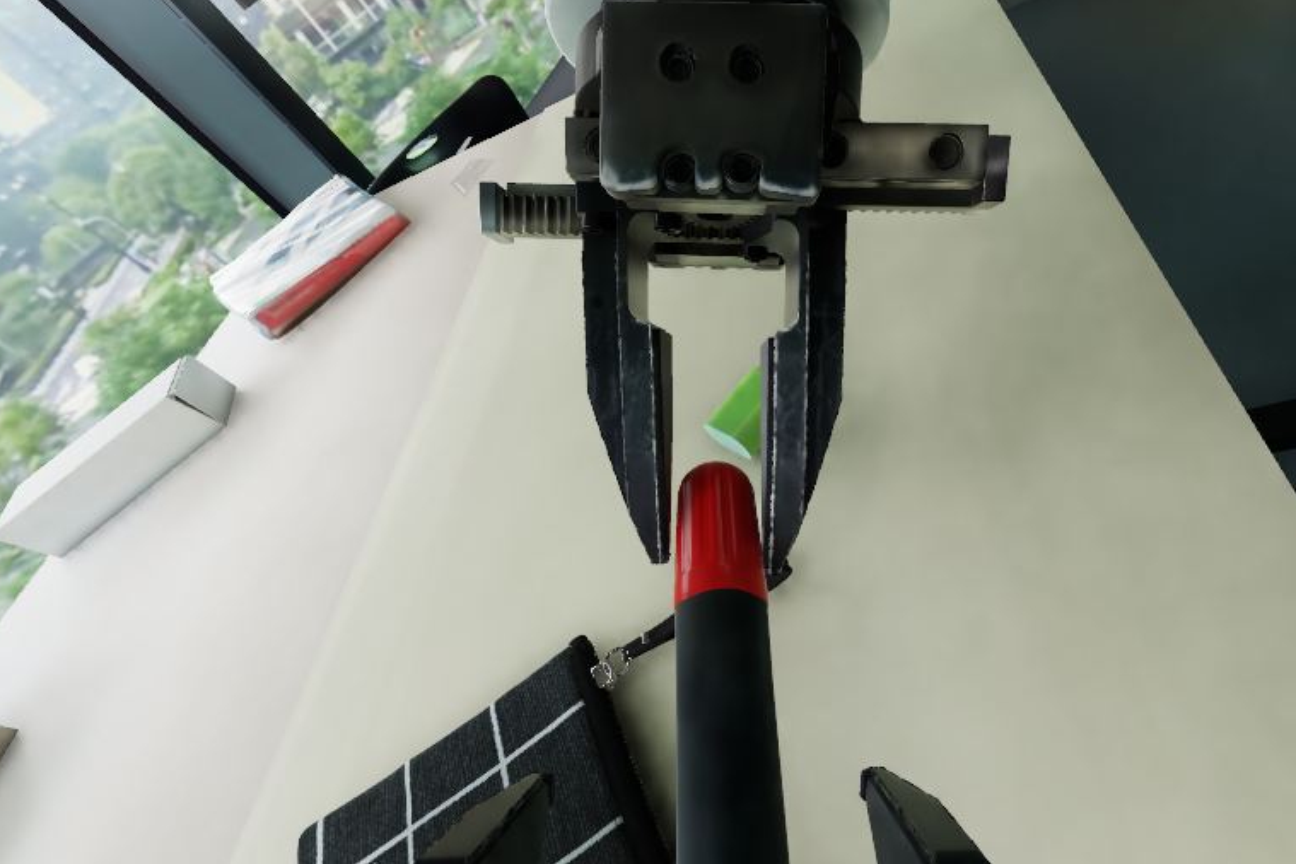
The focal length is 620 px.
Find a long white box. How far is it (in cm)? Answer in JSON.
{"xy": [145, 449], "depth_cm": 49.1}
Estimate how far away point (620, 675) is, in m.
0.231
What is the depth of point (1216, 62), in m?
1.378
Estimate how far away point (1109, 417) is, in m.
0.208
